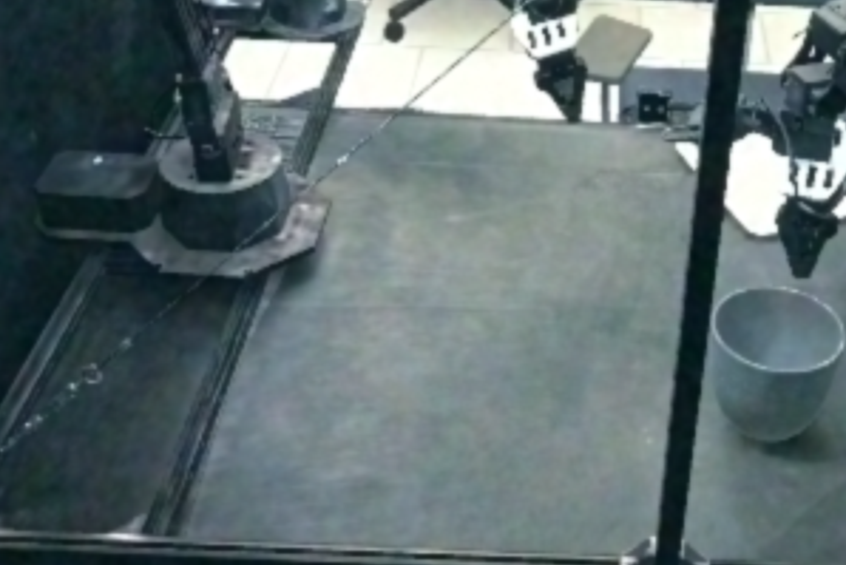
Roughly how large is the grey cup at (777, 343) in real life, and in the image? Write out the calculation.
True span ≈ 14.6 cm
Edge pixels: (777, 287), (777, 440)
Span in the image = 440 − 287 = 153 px
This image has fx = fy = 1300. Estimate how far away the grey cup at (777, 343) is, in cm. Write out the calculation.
Distance from the camera = focal length × true span ÷ span in the image = 1300 × 14.6 ÷ 153 = 124.1 cm
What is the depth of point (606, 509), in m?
1.151
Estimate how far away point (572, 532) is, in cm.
112.7
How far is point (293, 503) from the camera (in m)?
1.137
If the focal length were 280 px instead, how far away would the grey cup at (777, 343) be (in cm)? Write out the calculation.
Distance from the camera = focal length × true span ÷ span in the image = 280 × 14.6 ÷ 153 = 26.7 cm
